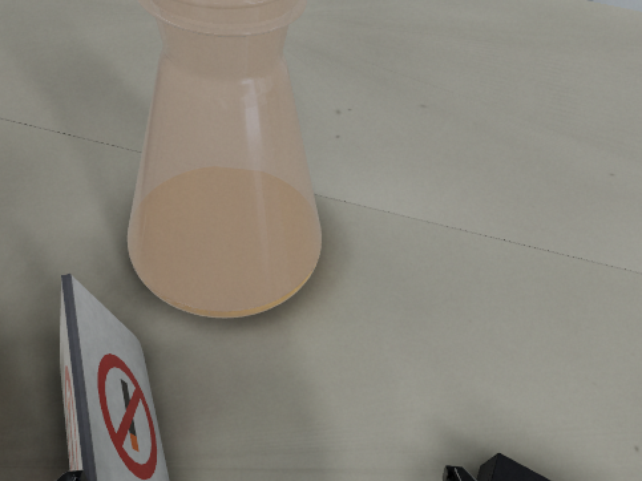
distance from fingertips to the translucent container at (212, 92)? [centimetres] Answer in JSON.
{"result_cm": 12.6}
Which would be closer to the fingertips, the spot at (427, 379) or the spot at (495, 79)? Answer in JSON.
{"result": "spot at (427, 379)"}
